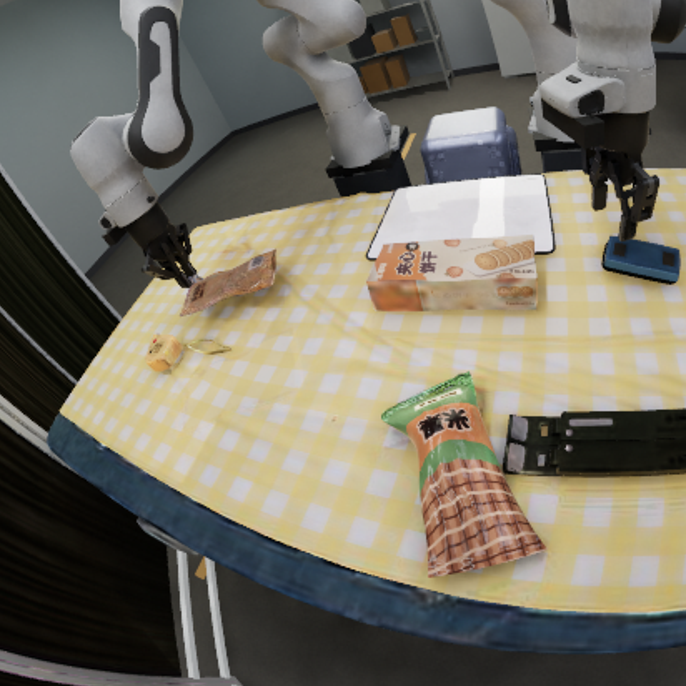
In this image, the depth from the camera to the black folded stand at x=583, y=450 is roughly 31.0 centimeters.
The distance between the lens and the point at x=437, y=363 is 45.5 centimeters.
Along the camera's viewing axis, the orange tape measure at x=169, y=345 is 62.5 centimeters out.
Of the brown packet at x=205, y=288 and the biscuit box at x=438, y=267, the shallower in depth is the biscuit box.
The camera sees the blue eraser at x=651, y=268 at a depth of 37.8 centimeters.
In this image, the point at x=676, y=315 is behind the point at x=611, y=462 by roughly 6.1 centimeters.
